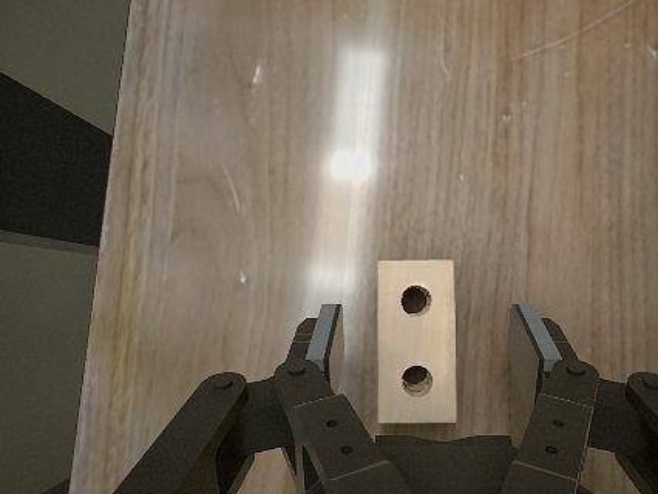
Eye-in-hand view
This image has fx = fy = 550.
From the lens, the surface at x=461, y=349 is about 23.6 cm away.
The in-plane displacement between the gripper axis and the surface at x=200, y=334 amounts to 9.5 cm to the left and 2.5 cm down.
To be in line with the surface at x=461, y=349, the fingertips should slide 1.7 cm to the right.
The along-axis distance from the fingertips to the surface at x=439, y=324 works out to 1.5 cm.
